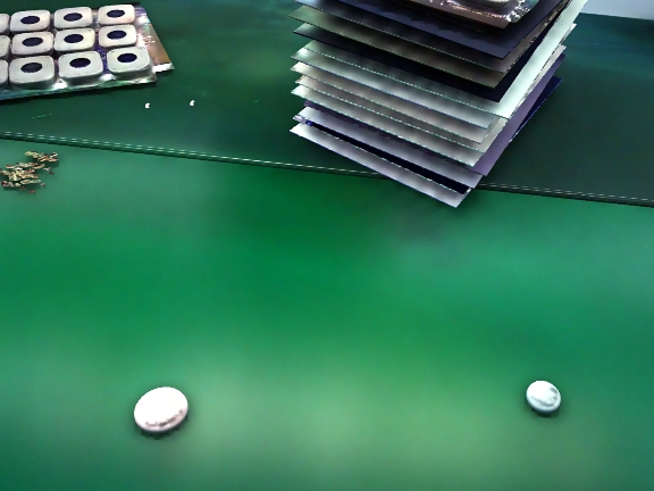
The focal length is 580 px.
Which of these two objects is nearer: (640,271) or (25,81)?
(640,271)

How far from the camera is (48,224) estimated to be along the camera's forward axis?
441 millimetres

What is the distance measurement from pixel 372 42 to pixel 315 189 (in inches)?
4.85

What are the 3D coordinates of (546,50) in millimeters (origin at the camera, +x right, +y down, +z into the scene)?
(176, -156, 456)

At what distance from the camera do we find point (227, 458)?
322 millimetres

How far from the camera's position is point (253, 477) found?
315 mm

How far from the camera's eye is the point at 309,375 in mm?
357

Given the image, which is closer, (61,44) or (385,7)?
(385,7)

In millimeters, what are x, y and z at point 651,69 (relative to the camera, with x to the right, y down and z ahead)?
(353, -191, 613)

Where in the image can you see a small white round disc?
(158, 415)

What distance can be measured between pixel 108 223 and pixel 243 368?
0.544ft

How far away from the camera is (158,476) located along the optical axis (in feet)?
1.03

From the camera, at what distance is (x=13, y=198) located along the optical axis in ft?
1.50

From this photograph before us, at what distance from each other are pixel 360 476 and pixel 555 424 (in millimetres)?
120

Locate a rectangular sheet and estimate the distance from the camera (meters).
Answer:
(124, 38), 0.599 meters

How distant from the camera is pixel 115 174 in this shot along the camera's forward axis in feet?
1.58

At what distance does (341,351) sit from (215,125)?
10.09 inches

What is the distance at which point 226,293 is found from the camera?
0.40 m

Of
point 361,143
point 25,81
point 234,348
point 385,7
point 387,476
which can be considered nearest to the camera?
point 387,476
